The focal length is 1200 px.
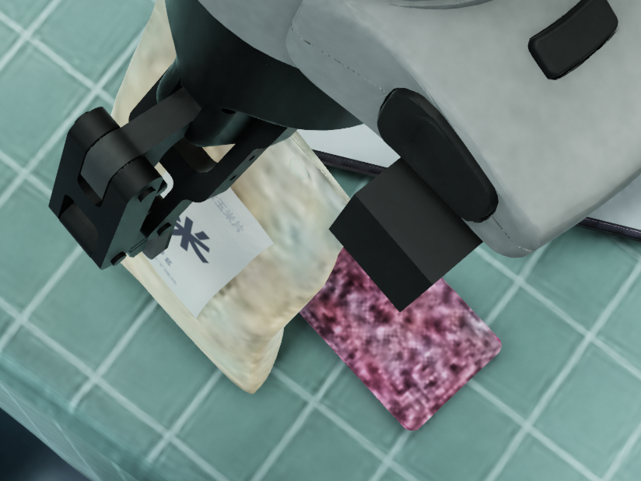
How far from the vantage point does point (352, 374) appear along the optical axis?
19.88 inches

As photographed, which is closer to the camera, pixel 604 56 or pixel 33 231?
pixel 604 56

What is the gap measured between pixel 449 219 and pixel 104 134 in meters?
0.10

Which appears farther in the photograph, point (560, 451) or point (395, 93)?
point (560, 451)

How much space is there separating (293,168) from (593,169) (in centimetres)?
17.4

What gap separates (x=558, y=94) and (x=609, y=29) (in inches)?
0.69

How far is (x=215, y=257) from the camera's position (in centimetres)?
43.7

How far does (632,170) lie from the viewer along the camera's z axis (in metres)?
0.24

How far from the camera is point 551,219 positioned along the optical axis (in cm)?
23.4

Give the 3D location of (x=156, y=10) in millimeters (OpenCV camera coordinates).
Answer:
(-56, -78, 409)

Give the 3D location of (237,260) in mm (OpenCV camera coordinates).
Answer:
(-30, 7, 431)

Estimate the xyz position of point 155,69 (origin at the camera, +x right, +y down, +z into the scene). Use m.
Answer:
(-0.058, -0.060, 0.423)

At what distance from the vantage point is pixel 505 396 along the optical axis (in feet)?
1.67

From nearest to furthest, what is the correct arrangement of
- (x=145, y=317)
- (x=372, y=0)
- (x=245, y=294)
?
(x=372, y=0), (x=245, y=294), (x=145, y=317)

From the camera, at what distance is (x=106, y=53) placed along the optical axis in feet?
1.71

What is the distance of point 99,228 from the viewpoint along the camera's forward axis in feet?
1.08

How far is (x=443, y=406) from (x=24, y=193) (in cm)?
19.9

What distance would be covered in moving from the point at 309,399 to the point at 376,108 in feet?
0.90

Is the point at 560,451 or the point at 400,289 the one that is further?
the point at 560,451

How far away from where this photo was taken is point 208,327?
1.539 feet

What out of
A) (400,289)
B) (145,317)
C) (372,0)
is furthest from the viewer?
(145,317)

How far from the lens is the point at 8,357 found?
1.638ft

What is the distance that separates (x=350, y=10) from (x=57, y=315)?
311 mm
